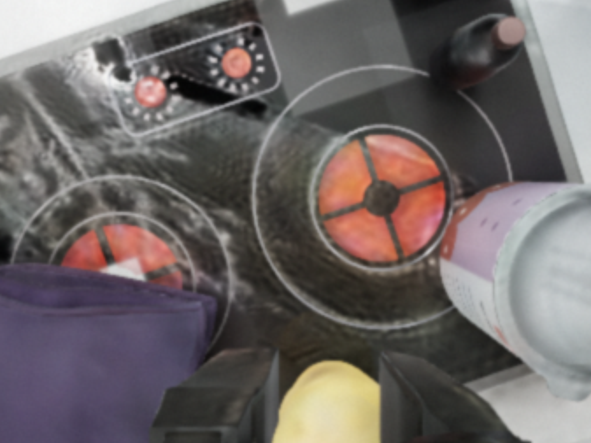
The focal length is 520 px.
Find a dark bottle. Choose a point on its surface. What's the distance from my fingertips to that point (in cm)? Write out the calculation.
Where the fingertips would meet: at (325, 392), depth: about 13.9 cm
Dark bottle: at (484, 41), depth: about 16.3 cm
Ahead = object depth - fingertip depth = 16.3 - 13.9 = 2.4 cm
Right of the fingertips: about 5.2 cm
Down from the fingertips: about -10.1 cm
Straight-line distance = sqrt(ahead^2 + right^2 + down^2) = sqrt(2.4^2 + 5.2^2 + (-10.1)^2) = 11.6 cm
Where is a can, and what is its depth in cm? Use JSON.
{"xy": [512, 253], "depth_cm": 15.8}
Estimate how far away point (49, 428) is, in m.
0.202
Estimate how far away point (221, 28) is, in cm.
20.9
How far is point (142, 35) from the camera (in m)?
0.208
